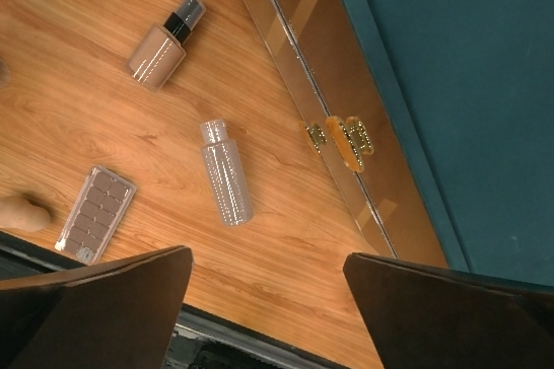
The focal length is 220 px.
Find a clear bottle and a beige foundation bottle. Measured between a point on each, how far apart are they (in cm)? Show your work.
Clear bottle: at (221, 155), depth ≈ 22.9 cm
Beige foundation bottle: at (151, 59), depth ≈ 20.8 cm
Offset in the image plane ≈ 10.7 cm
Depth offset = 22.9 - 20.8 = 2.1 cm
Distance = √(offset in the image plane² + depth offset²) = √(10.7² + 2.1²) = 10.9 cm
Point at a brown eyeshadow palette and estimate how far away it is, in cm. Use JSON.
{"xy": [93, 217], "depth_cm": 27.7}
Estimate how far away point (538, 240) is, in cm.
12.1
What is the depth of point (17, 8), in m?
0.227
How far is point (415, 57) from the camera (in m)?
0.097
